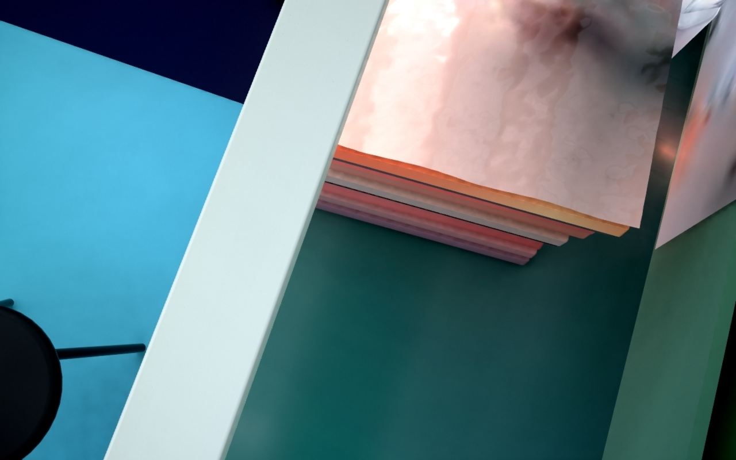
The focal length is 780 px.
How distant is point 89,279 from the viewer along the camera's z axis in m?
1.95

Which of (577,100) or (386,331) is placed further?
(386,331)

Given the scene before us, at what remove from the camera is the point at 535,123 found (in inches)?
39.33

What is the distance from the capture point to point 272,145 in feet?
1.55

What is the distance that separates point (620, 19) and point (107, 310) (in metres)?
1.41

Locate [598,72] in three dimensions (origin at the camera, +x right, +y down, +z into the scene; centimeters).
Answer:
(30.0, -20.4, 102.0)

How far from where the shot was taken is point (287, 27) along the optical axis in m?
0.49

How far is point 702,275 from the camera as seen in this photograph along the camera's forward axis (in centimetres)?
105.3

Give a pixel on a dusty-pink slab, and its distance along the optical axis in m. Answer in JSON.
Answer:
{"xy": [332, 198], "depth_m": 1.224}

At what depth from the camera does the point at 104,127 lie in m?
2.04

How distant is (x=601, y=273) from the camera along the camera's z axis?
4.257ft

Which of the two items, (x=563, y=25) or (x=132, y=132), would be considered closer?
(x=563, y=25)

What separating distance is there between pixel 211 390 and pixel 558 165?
66.1 centimetres

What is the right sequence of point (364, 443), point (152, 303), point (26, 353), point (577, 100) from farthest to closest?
point (152, 303), point (26, 353), point (364, 443), point (577, 100)

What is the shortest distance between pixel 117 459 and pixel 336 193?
820 mm

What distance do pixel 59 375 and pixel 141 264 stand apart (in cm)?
54.5

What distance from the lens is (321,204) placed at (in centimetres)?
125.2

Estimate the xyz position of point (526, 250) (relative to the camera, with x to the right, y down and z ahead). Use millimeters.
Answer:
(249, 33, 1231)
